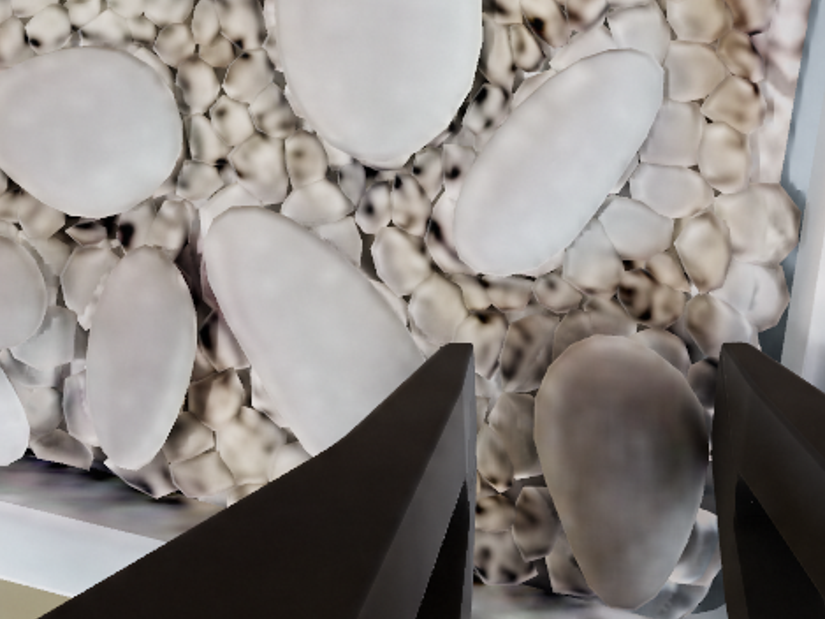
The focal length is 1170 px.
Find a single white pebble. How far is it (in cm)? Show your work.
Position in the image: (530, 166)
Endpoints: (469, 266), (642, 51)
Size in pixels = sqrt((642 - 469)^2 + (266 - 51)^2) = 276 px
Real size ≈ 3.0 cm
Depth = focal length * real size / size in pixels = 1170 * 3.0 / 276 = 12.7 cm
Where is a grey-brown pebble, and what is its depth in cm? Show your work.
Position in the image: (634, 496)
Endpoints: (584, 339), (672, 571)
Size in pixels = sqrt((672 - 584)^2 + (571 - 339)^2) = 248 px
Real size ≈ 2.6 cm
Depth = focal length * real size / size in pixels = 1170 * 2.6 / 248 = 12.3 cm
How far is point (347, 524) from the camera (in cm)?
6.9
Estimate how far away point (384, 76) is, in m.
0.130
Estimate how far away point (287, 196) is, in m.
0.144
